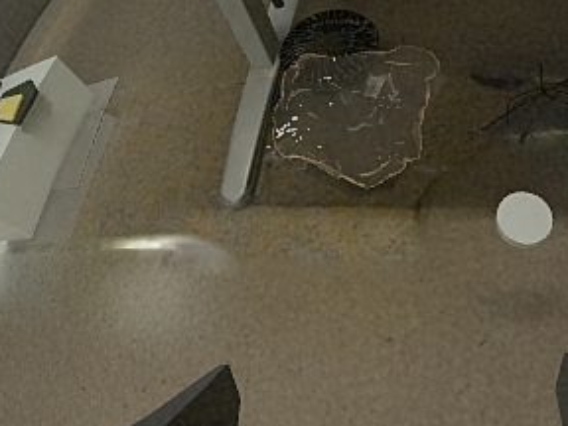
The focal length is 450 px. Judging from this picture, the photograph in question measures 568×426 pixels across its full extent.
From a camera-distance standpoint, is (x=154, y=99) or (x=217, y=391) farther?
(x=154, y=99)

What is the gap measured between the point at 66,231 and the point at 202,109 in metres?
0.429

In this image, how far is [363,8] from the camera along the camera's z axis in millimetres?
1023

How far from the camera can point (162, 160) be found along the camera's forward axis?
998 millimetres

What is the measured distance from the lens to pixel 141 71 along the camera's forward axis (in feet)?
3.876

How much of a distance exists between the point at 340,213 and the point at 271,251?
13.9 cm

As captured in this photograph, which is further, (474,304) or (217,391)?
(474,304)

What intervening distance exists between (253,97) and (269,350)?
1.704ft

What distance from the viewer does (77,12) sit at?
5.024 ft

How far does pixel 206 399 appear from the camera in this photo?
9.8cm

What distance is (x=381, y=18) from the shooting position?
38.97 inches

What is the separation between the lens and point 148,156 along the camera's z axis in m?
1.020

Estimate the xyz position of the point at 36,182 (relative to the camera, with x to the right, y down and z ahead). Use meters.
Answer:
(-0.642, -0.108, 1.062)

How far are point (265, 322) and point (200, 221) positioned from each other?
0.834ft

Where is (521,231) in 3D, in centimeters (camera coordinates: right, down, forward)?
(22.1, 1.1, 38.1)

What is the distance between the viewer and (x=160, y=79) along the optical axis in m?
1.132

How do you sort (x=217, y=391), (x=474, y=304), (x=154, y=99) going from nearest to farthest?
(x=217, y=391) < (x=474, y=304) < (x=154, y=99)

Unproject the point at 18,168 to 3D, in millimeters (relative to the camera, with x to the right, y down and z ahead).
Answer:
(-663, -141, 1004)

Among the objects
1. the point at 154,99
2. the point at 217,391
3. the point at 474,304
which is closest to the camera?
the point at 217,391

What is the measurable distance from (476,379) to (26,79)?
4.118 ft

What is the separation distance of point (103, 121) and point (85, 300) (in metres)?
0.486

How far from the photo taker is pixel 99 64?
50.58 inches
